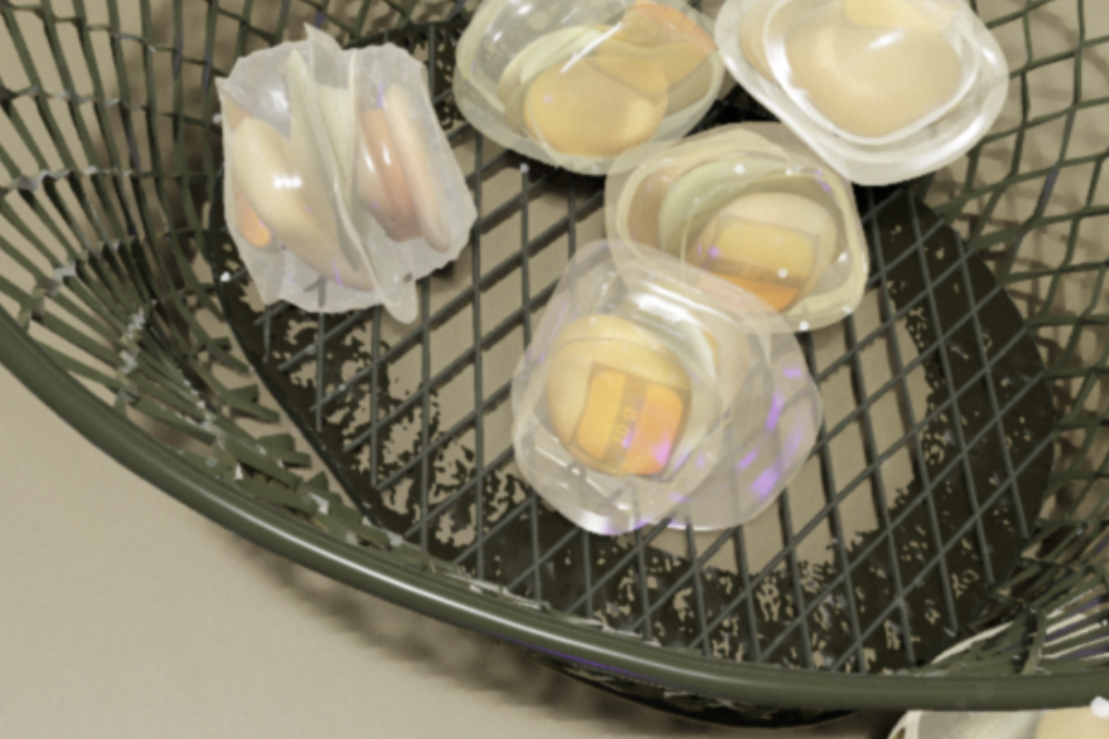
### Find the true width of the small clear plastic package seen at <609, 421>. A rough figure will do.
~5 centimeters

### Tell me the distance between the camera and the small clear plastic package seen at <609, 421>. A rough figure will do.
~20 centimeters

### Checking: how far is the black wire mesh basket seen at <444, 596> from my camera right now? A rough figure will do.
~11 centimeters

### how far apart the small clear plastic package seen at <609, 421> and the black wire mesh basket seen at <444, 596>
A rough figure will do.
~10 centimeters

